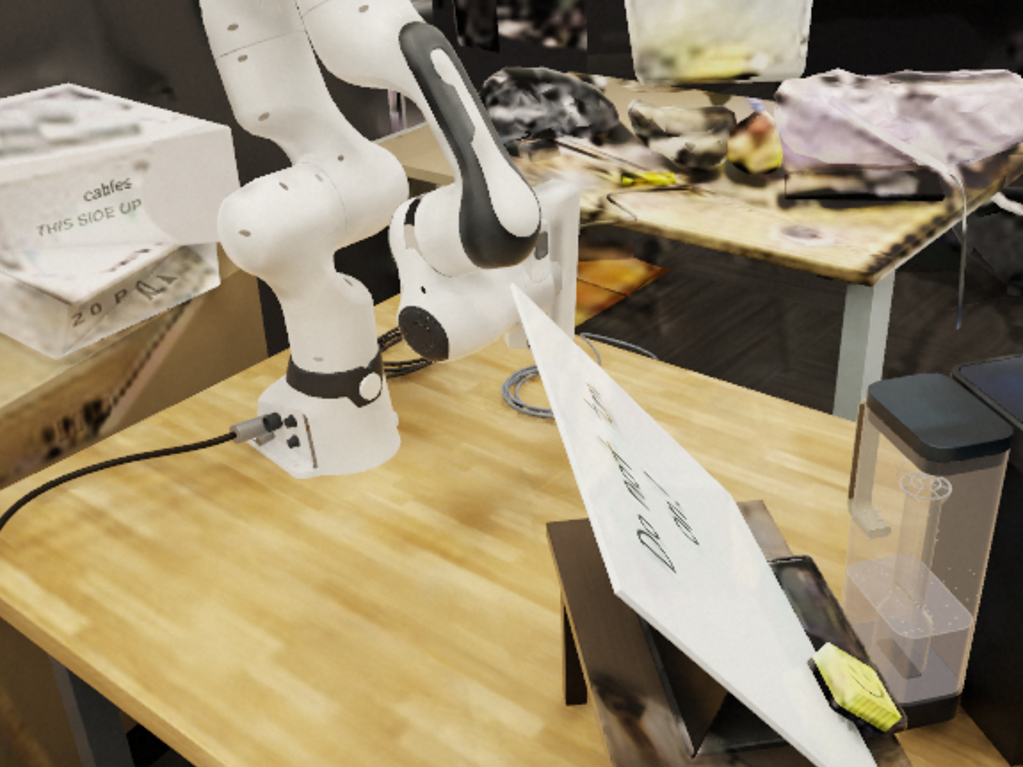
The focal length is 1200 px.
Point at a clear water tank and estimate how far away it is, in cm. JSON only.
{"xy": [906, 627], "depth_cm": 103.5}
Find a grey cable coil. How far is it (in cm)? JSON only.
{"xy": [525, 372], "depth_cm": 171.7}
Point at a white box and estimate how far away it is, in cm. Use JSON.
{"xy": [155, 178], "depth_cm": 179.6}
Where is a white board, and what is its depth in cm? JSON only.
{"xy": [682, 579], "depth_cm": 72.7}
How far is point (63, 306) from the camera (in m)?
1.706
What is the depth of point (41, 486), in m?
1.525
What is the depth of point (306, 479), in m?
1.535
